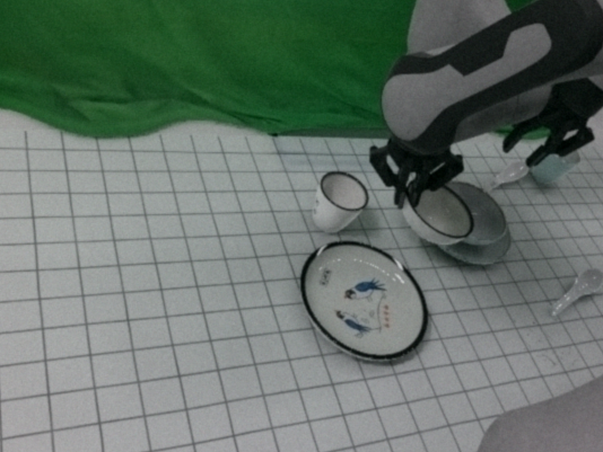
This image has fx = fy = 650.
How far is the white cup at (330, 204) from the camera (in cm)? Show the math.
Actual span: about 9.1 cm
Edges: (313, 222), (357, 178)
Span in pixels = sqrt((357 - 313)^2 + (222 - 178)^2) = 62 px
Depth = focal length * actual span / span in pixels = 650 * 9.1 / 62 = 95.4 cm
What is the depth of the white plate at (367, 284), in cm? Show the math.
Actual span: about 18.8 cm
Edges: (314, 251), (413, 350)
Span in pixels = sqrt((413 - 314)^2 + (350 - 251)^2) = 140 px
Depth = focal length * actual span / span in pixels = 650 * 18.8 / 140 = 87.3 cm
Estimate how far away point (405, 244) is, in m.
1.007
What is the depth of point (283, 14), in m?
0.972
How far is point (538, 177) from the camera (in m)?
1.240
